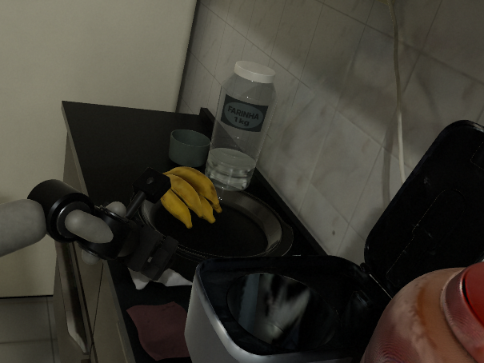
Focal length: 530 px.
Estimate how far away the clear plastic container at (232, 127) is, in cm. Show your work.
Actual span ~ 12.0 cm
Opposite edges: (214, 121), (264, 138)
Span in the image = sqrt((264 - 214)**2 + (138 - 121)**2) = 53 px
Distance from the camera = focal length * actual span / span in the image = 530 * 12.0 / 53 = 120.0 cm
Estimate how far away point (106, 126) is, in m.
1.40
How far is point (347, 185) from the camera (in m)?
0.99
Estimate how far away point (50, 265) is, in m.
1.93
